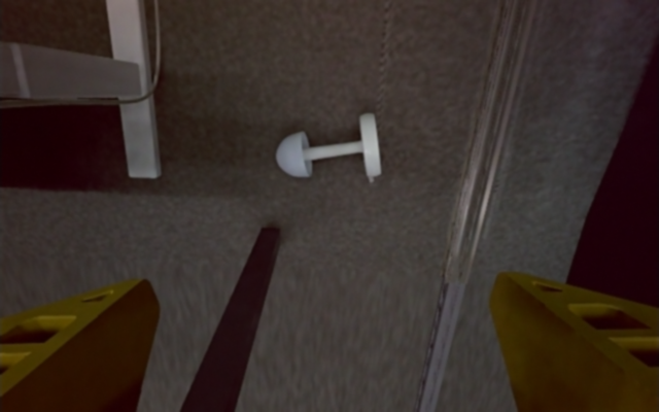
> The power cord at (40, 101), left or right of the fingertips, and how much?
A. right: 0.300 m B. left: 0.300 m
B
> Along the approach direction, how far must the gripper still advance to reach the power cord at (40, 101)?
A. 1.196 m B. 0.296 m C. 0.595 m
B
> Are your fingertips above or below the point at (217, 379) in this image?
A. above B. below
A
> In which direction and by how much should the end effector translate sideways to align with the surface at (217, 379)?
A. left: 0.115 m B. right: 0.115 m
A
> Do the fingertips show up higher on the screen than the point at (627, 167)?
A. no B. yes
A
